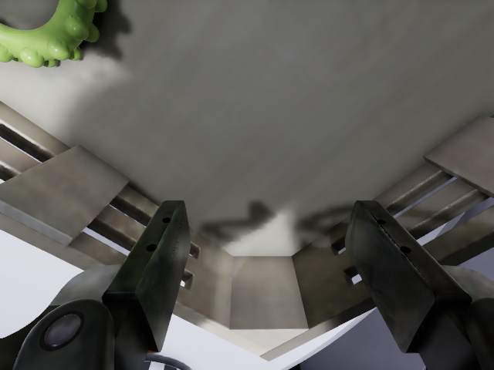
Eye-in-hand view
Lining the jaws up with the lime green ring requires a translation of 91 mm left and 56 mm up.
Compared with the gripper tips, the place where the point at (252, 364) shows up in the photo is lower.
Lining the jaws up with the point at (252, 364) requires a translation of 1 mm left and 233 mm down.
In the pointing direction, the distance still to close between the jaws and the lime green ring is 32 mm.
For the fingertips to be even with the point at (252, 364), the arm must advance 52 mm.
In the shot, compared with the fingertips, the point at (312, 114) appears higher.
